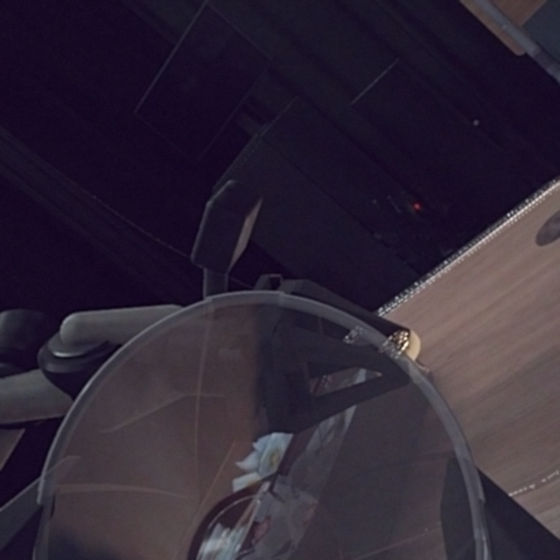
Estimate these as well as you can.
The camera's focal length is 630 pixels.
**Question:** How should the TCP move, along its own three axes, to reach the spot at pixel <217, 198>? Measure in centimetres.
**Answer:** left 3.2 / down 3.9 / forward 24.3

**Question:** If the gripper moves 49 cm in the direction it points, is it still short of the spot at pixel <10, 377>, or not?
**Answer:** Nope

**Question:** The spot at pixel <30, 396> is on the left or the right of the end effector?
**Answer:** left

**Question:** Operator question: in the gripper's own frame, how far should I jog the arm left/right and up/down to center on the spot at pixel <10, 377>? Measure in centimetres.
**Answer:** left 16.4 / down 15.2

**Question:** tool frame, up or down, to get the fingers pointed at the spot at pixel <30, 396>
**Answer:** down

